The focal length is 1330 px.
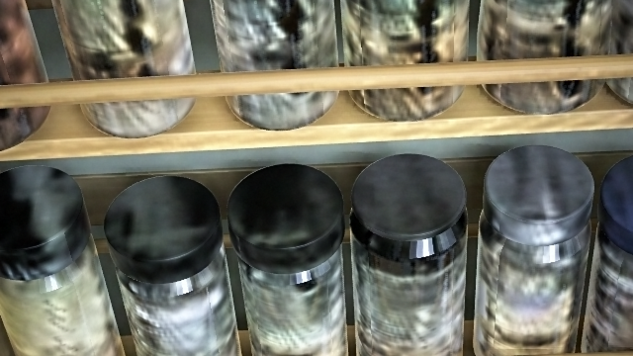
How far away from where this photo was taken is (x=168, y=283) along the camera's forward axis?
1.706 ft

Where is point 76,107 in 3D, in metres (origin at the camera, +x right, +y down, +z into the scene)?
(-0.088, -0.026, 0.490)

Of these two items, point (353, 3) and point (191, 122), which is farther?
point (191, 122)

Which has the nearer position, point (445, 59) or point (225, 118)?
point (445, 59)

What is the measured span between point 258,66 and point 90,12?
0.192 feet

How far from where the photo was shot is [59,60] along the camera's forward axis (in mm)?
538

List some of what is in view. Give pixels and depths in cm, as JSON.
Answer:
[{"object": "spice jar", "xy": [422, 303], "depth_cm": 53.0}]

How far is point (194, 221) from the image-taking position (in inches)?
20.36

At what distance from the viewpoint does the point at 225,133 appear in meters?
0.48

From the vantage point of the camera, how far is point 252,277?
528 millimetres

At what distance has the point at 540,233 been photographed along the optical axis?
0.51 meters

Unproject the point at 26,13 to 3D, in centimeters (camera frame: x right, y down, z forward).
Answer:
(-9.9, -5.6, 45.4)

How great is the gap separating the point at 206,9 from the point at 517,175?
0.453 feet

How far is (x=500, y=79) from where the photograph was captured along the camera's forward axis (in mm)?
429

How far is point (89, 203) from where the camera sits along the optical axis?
597mm

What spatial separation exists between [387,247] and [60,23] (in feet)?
0.50

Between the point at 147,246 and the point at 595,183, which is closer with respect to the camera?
the point at 147,246

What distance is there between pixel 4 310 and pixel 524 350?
0.708 feet
